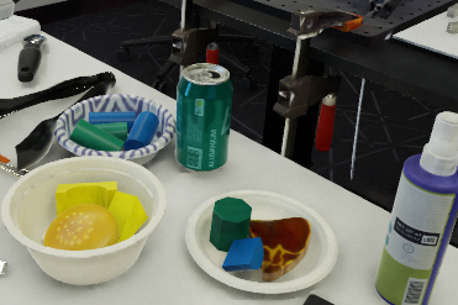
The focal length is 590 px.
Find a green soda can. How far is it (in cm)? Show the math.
Location: (193, 108)
Edges: (202, 172), (205, 63)
Size in the image = √((205 - 202)² + (172 - 63)²) = 109 px
Actual size ≈ 12.9 cm
Distance = focal length · actual size / size in the image = 590 · 12.9 / 109 = 69.8 cm
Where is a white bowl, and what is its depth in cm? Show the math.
Location: (27, 204)
Edges: (34, 259), (139, 164)
Size in the image = √((139 - 34)² + (259 - 164)²) = 142 px
Actual size ≈ 14.3 cm
Distance = focal length · actual size / size in the image = 590 · 14.3 / 142 = 59.4 cm
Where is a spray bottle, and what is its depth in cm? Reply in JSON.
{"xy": [412, 257], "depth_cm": 50.3}
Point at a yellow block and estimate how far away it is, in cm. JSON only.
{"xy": [133, 213], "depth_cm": 57.0}
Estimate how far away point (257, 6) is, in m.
0.791
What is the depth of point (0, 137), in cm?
76.9
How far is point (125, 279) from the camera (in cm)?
55.6
